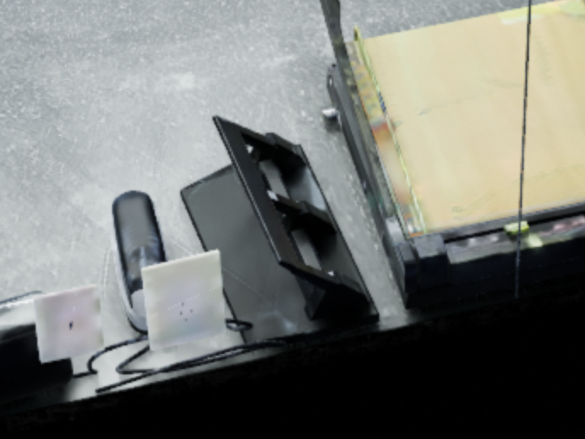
[INFO] the black angular desk accessory located at (284, 213) camera range: 13 feet.
[INFO] distance from the black angular desk accessory located at (284, 213) to the surface at (7, 353): 1 foot.
[INFO] straight-line distance the surface at (308, 414) to the surface at (417, 176): 1 foot.
[INFO] true distance the surface at (485, 65) to the surface at (242, 21): 1 foot.
